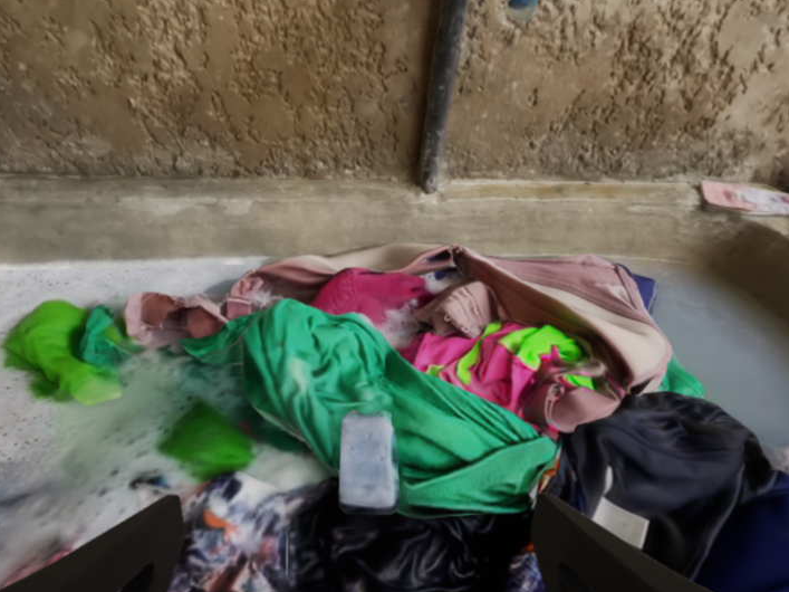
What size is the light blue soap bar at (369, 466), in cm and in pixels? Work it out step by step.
Physical span: about 5.9 cm
Endpoints: (369, 412), (369, 514)
Span in pixels = 514 - 412 = 102 px
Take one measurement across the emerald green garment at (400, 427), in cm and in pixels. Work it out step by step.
Physical span: about 25.1 cm
Endpoints: (234, 318), (522, 508)
Span in pixels = sqrt((522 - 234)^2 + (508 - 318)^2) = 345 px
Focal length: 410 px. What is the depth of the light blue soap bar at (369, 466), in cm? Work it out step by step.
Distance from the camera = focal length * physical span / span in pixels = 410 * 5.9 / 102 = 23.7 cm
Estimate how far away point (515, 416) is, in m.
0.260
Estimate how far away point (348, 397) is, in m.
0.281
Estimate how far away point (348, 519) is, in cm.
25.6
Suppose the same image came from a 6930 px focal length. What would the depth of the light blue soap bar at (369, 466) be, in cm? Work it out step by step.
Distance from the camera = focal length * physical span / span in pixels = 6930 * 5.9 / 102 = 400.9 cm
